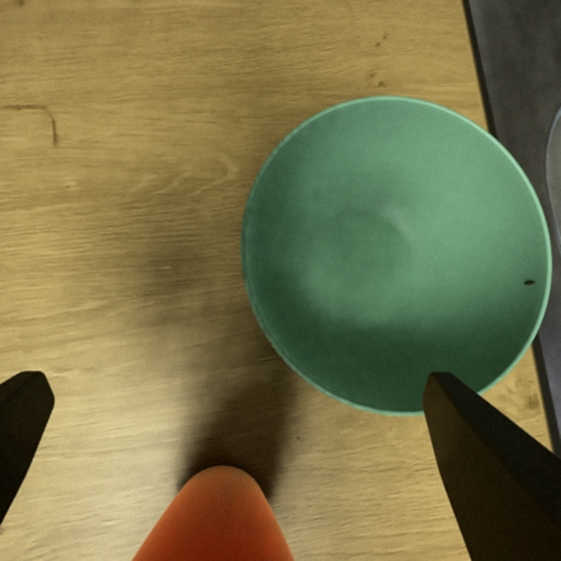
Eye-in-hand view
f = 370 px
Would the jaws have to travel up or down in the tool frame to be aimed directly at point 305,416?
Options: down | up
down

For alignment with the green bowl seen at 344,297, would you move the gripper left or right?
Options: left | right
right

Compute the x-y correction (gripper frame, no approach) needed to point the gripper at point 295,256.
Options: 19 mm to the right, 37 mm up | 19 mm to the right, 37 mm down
19 mm to the right, 37 mm down

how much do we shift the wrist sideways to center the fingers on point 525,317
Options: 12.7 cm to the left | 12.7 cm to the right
12.7 cm to the right

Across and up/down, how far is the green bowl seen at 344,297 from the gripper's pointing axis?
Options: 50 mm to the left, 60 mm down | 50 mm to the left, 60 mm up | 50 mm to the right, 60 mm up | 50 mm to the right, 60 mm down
50 mm to the right, 60 mm down

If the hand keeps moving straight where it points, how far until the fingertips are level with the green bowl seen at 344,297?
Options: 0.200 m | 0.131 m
0.131 m

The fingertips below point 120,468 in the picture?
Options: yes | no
no

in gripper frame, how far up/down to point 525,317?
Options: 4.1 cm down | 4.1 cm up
4.1 cm down

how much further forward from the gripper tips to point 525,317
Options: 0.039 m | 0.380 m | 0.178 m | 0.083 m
0.083 m

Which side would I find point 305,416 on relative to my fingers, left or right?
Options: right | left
right

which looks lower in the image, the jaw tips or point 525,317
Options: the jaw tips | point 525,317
the jaw tips

